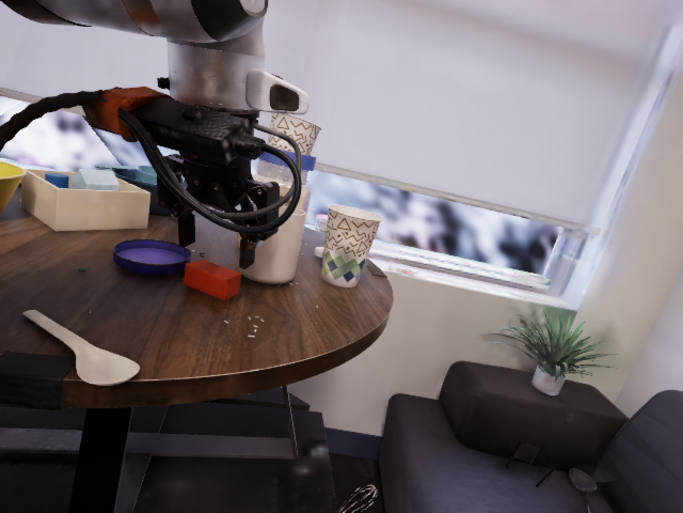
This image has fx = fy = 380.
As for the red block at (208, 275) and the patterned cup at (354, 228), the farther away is the patterned cup.
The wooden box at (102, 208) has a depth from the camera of 57.8 cm.
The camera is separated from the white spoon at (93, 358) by 29.0 cm.
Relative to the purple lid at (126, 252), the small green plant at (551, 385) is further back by 86.2 cm.
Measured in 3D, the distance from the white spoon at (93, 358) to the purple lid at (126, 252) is 25.8 cm.
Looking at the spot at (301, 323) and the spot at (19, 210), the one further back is the spot at (19, 210).
